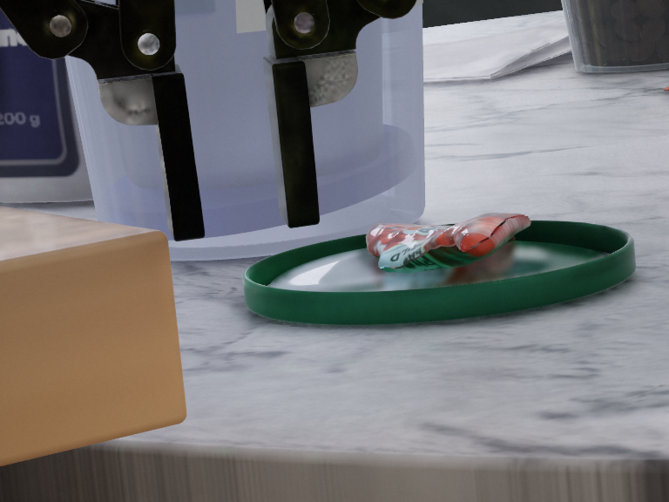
A string stretched from the white rectangular sheet at 493,52 to the spot at 654,301 would measure 55.0 centimeters.
Between the green lid at 353,295 and the white rectangular sheet at 493,52, the lens is nearest to the green lid.
The red packet at 390,244 sits 57.6 centimeters from the camera.
When the spot at 96,16 and the spot at 548,369 are compared by distance to the camera, the closer is the spot at 548,369.
Relative to the camera, the spot at 510,326 is deeper than the spot at 542,422 by 8.6 centimeters.
The camera sees the spot at 654,301 at a depth of 53.5 centimeters.
The Euclidean distance from the green lid at 353,295 to the red packet at 390,244 measures 4.1 centimeters.
